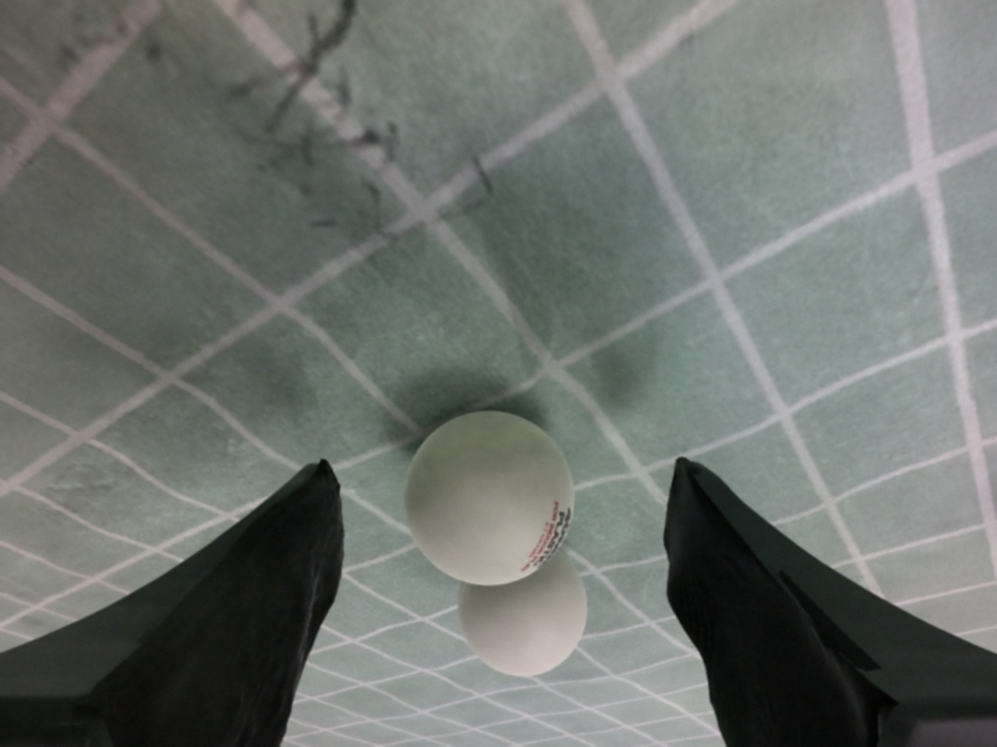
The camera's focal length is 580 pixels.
[INFO] breadth of the white table tennis ball at <456, 509>: 3.8 cm
[INFO] the white table tennis ball at <456, 509> depth (from camera): 11.9 cm
